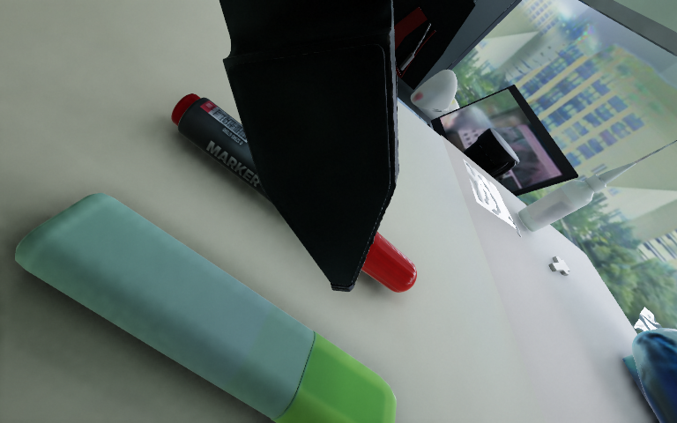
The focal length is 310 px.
> Okay, and how long is the green highlighter at [80, 263]?
2.9 inches
> From where the camera stands, is the green highlighter at [80, 263] or the clear plastic packaging at [478, 182] closer?
the green highlighter
